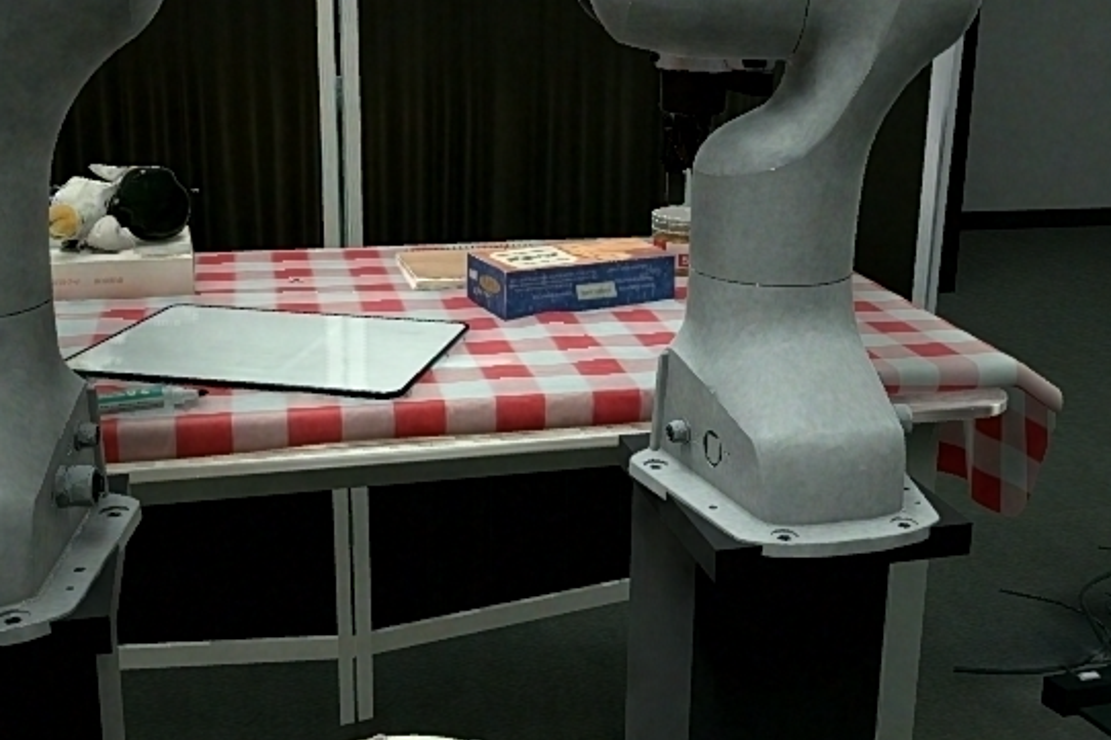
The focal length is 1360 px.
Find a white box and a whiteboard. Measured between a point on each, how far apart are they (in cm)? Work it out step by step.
White box: pixel (185, 279), depth ≈ 139.4 cm
Whiteboard: pixel (273, 355), depth ≈ 118.4 cm
Difference across the image ≈ 16.6 cm
Depth difference = 139.4 - 118.4 = 21.0 cm
Distance = √(difference across the image² + depth difference²) = √(16.6² + 21.0²) = 26.8 cm
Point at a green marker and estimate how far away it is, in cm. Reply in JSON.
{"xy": [105, 400], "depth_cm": 103.2}
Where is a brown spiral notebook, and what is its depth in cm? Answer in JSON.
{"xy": [447, 263], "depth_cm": 152.3}
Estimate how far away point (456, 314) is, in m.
1.360
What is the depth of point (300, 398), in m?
1.089
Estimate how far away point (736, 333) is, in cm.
86.6
